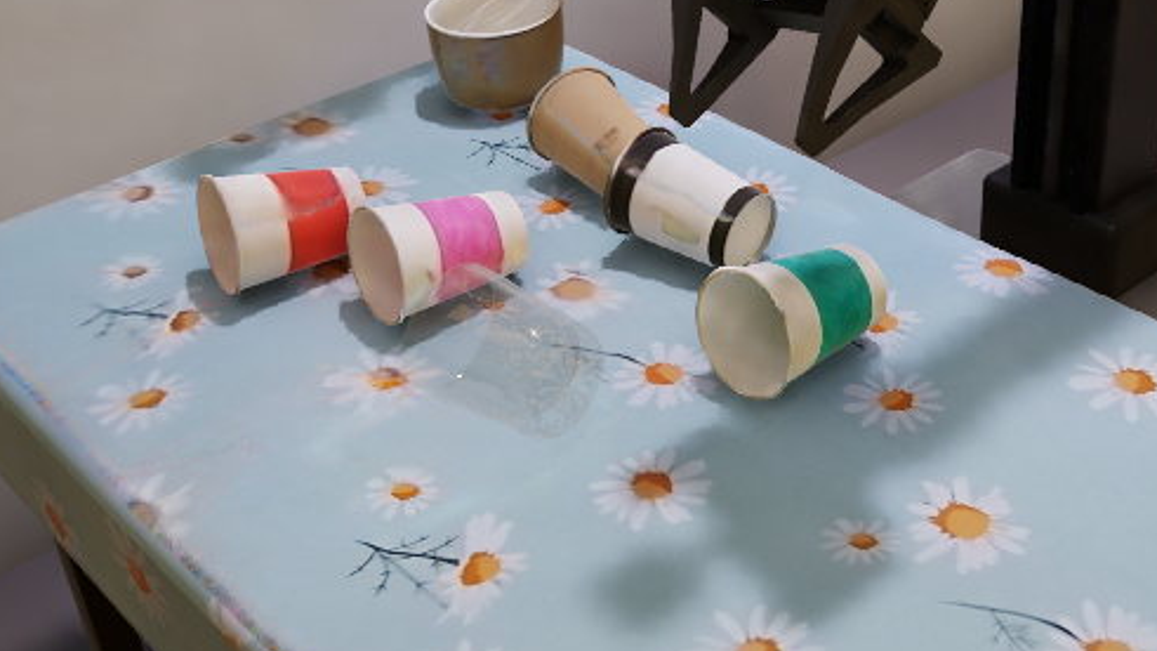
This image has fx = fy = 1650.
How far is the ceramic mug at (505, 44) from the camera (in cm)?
121.9
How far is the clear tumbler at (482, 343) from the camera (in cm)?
91.6
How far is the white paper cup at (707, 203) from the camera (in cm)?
105.6
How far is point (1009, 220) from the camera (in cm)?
160.0
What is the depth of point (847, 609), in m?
0.80
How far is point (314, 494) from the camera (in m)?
0.88
